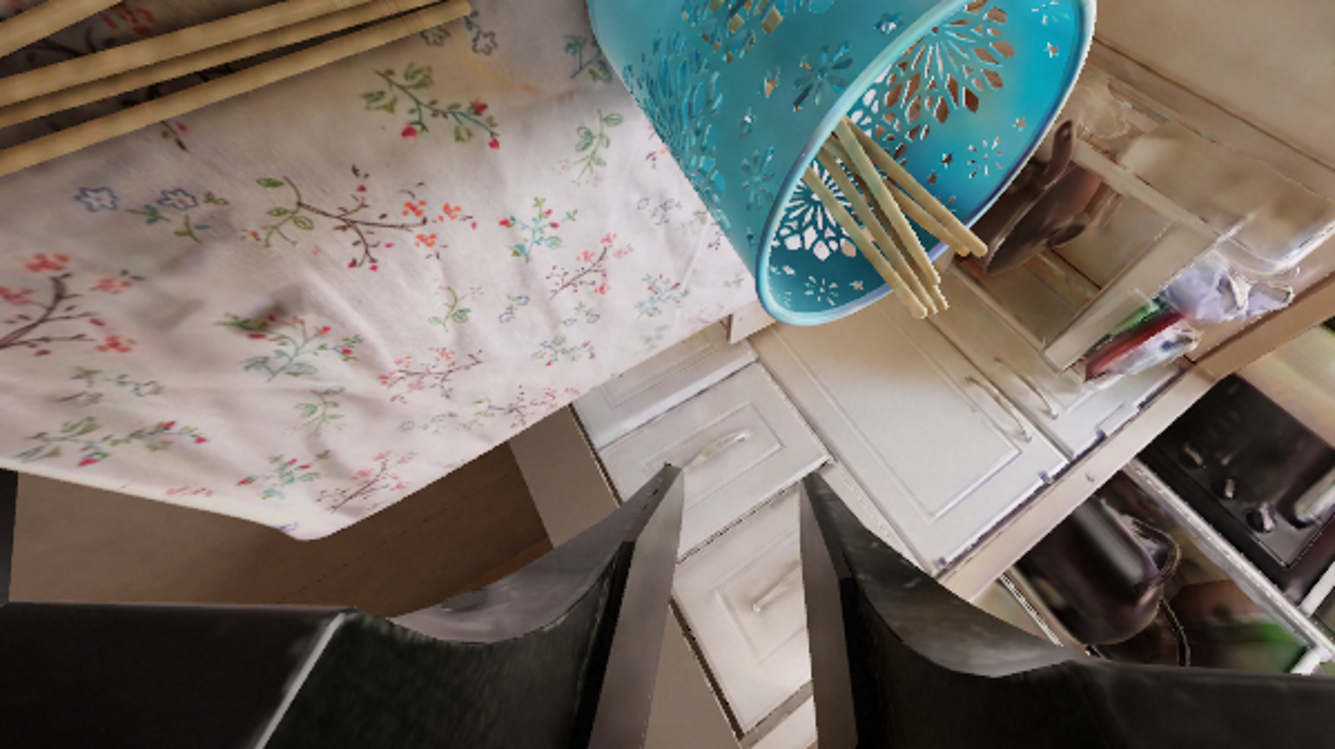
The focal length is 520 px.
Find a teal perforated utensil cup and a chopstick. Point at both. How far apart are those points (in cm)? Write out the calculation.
Teal perforated utensil cup: at (743, 192), depth ≈ 14.7 cm
Chopstick: at (223, 32), depth ≈ 15.7 cm
Difference across the image ≈ 16.7 cm
Depth difference = 15.7 - 14.7 = 1.0 cm
Straight-line distance = √(difference across the image² + depth difference²) = √(16.7² + 1.0²) = 16.7 cm
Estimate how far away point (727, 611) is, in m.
0.718
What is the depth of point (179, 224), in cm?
19.3
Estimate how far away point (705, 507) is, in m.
0.791
